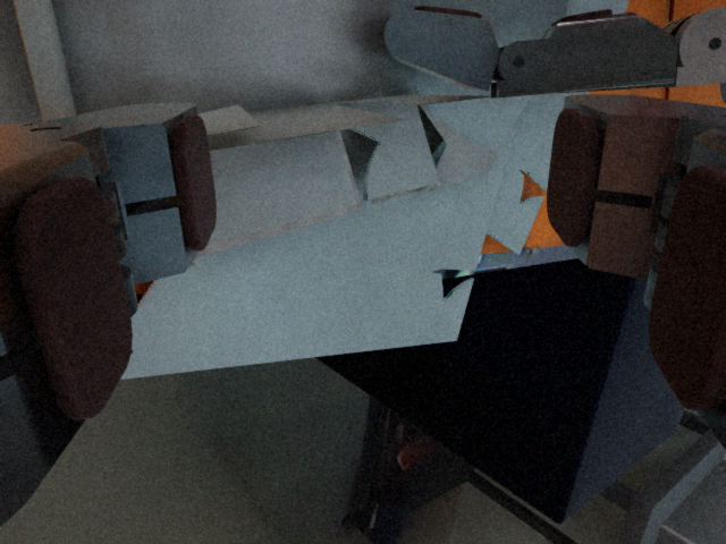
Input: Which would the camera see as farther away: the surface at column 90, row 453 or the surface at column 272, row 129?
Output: The surface at column 90, row 453
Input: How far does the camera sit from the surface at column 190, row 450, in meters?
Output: 1.35 m
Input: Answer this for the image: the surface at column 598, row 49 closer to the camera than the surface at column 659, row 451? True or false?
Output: True
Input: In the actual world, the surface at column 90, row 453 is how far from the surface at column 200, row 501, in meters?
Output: 0.36 m
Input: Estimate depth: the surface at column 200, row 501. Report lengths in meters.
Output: 1.42 m
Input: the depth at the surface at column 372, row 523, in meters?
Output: 1.83 m
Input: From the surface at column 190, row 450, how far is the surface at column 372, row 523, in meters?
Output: 0.78 m
